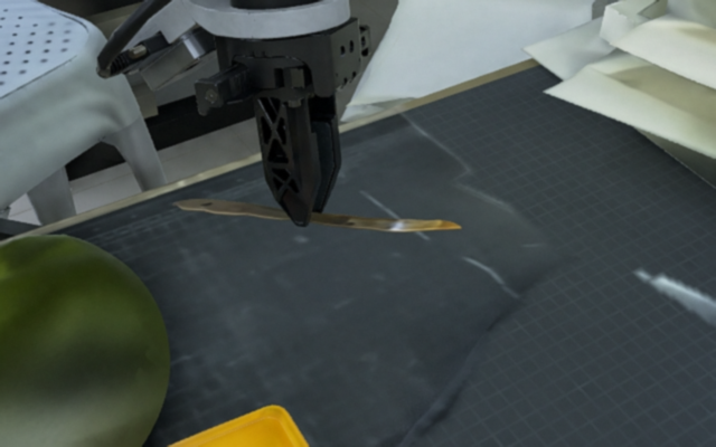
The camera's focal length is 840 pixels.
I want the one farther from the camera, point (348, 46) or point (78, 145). Of point (348, 46) and point (78, 145), the more remote from the camera is point (78, 145).
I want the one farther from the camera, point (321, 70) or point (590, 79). Of point (321, 70) and point (590, 79), the more remote from the camera is point (590, 79).
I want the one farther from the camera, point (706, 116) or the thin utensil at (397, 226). Of point (706, 116) and the thin utensil at (397, 226), the more remote from the camera is point (706, 116).
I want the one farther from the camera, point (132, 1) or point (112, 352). Of point (132, 1) and point (112, 352), the more remote from the camera is point (132, 1).
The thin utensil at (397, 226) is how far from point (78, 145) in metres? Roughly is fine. The 3D distance between point (78, 145) and the thin utensil at (397, 226) comes to 0.70 m.
